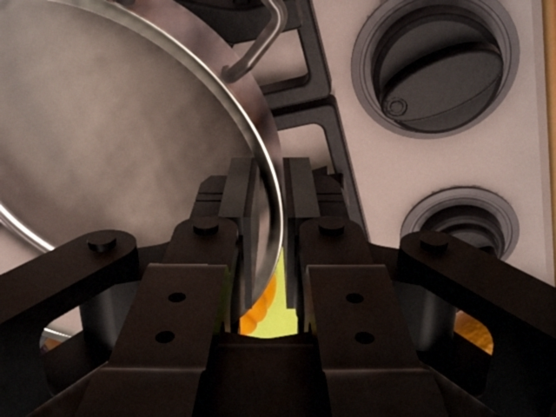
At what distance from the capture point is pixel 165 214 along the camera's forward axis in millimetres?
187

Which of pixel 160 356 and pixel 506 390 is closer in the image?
pixel 160 356

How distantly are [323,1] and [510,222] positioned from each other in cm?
12.8

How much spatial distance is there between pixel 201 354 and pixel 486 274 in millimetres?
52

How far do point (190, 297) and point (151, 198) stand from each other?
10.2 cm

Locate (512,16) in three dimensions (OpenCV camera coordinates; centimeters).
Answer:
(8.6, -7.1, 22.7)

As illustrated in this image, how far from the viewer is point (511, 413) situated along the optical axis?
0.10 metres

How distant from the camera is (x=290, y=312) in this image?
0.28 meters

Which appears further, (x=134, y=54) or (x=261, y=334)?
(x=261, y=334)

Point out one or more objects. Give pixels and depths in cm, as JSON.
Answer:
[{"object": "knob", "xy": [439, 59], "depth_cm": 21.6}]

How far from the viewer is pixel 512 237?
0.28 m

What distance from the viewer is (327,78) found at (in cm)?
23.5

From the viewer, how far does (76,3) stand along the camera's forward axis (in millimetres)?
123

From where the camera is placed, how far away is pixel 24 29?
0.16 m

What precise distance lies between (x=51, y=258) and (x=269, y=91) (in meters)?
0.15

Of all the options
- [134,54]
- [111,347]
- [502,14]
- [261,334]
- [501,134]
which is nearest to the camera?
[111,347]

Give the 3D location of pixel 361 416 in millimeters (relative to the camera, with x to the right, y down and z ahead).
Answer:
(9, 21, 63)

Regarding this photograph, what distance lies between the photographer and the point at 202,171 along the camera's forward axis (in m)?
0.18
